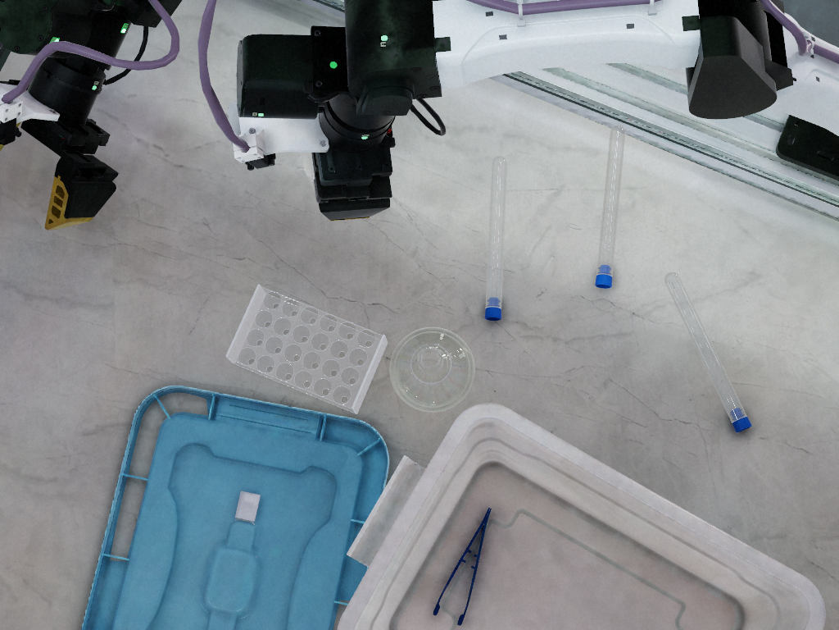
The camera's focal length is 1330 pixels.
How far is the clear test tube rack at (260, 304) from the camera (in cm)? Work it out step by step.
Physical size ≈ 13.5 cm
Edge pixels: (241, 321), (373, 375)
Size in the image = √((373 − 241)² + (375 − 321)²) = 143 px
Depth = focal length × physical size / size in the image = 1330 × 13.5 / 143 = 125.6 cm
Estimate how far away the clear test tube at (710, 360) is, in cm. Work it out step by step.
Physical size ≈ 15.1 cm
Edge pixels: (668, 272), (739, 419)
Size in the image = √((739 − 668)² + (419 − 272)²) = 163 px
Depth = focal length × physical size / size in the image = 1330 × 15.1 / 163 = 123.2 cm
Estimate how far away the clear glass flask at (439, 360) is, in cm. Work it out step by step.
Physical size ≈ 7.7 cm
Edge pixels: (402, 399), (461, 339)
Size in the image = √((461 − 402)² + (399 − 339)²) = 84 px
Depth = focal length × physical size / size in the image = 1330 × 7.7 / 84 = 121.9 cm
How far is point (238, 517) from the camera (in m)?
1.23
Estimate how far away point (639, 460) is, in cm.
122.7
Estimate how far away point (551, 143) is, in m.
1.30
